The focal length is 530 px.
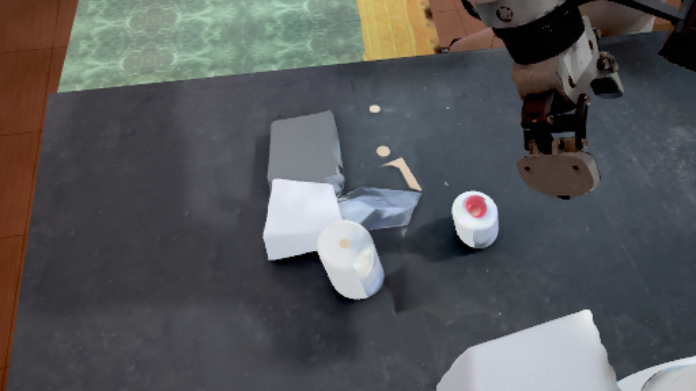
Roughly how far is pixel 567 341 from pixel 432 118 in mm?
436

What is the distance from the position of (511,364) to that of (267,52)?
2.814 feet

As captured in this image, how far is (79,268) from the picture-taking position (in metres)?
0.614

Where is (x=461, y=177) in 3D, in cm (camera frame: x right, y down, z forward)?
(15.0, -2.4, 69.7)

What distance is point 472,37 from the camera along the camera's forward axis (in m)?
1.298

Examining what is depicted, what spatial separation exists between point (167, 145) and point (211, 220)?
0.437 ft

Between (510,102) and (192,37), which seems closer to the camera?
(510,102)

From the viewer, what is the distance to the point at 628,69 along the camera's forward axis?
0.807 metres

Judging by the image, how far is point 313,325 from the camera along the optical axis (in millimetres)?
590

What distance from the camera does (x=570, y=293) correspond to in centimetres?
61.9

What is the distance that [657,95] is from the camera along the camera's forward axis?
0.782 m

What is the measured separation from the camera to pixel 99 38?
41.92 inches

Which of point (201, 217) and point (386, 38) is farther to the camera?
point (386, 38)

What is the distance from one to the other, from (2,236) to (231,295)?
145.0 cm

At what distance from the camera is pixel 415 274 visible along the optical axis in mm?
624

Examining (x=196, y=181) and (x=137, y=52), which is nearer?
(x=196, y=181)

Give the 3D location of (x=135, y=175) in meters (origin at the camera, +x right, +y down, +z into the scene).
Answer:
(-0.275, -0.025, 0.681)
